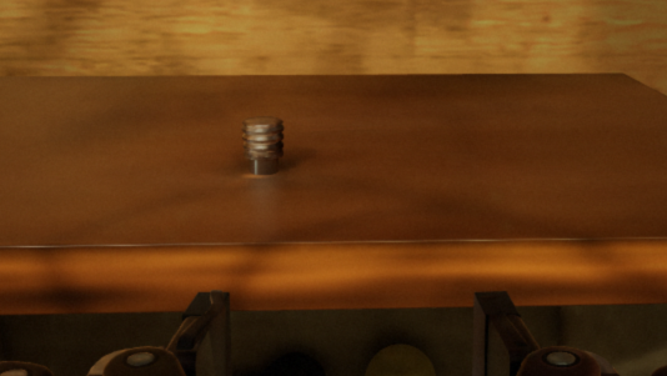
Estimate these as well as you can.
1. Need depth of point (156, 350) from the camera. Reply in plain English.
Relative to the camera, point (156, 350) sits at a depth of 13.6cm.
2. Need depth of point (521, 164) from the camera. Reply in plain English.
Relative to the camera, point (521, 164) sits at a depth of 26.7cm.
3. Need depth of point (662, 155) from the camera. Reply in plain English.
Relative to the camera, point (662, 155) sits at a depth of 27.6cm.
4. Need depth of point (287, 294) from the camera. Reply in plain English.
Relative to the camera, point (287, 294) sits at a depth of 20.9cm.
5. Need depth of point (175, 225) from the camera. Reply in plain English.
Relative to the camera, point (175, 225) sits at a depth of 21.6cm.
